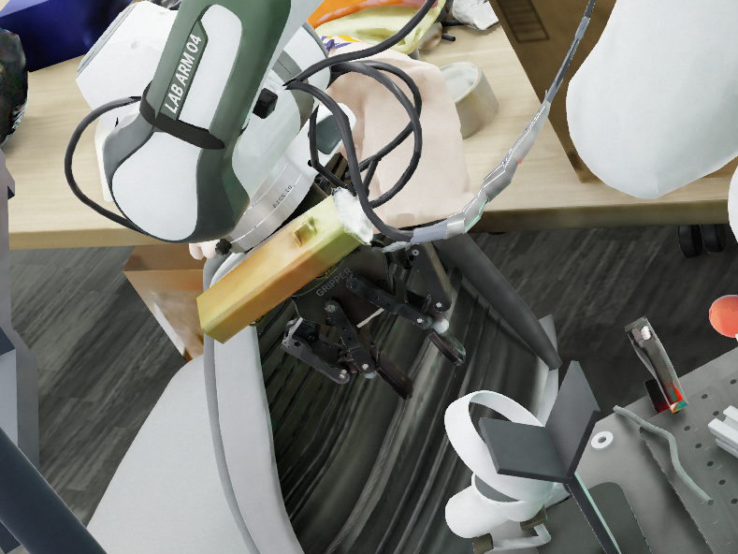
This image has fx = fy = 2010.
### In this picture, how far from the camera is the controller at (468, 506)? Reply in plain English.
Close to 1.6 meters.

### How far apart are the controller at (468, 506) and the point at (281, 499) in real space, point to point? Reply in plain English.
Estimated: 0.3 meters.

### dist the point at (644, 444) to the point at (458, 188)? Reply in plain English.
My estimate is 0.3 meters.

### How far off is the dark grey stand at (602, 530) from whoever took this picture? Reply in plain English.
The camera is 1.5 meters from the dark grey stand at (602, 530).

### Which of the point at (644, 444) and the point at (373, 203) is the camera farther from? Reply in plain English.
Looks like the point at (644, 444).

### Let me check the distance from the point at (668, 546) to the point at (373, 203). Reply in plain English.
About 0.4 meters.

